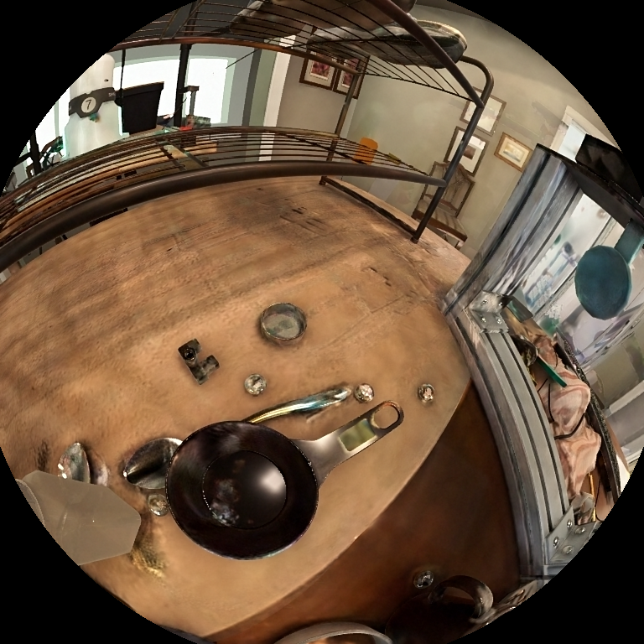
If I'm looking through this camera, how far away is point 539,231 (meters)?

0.174m.

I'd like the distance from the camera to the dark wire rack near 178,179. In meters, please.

0.105m.

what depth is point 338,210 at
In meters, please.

0.447m.

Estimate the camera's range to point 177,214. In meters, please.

0.331m.

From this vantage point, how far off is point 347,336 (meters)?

0.246m.

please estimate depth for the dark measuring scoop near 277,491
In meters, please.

0.135m.

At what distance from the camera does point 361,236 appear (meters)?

0.397m.

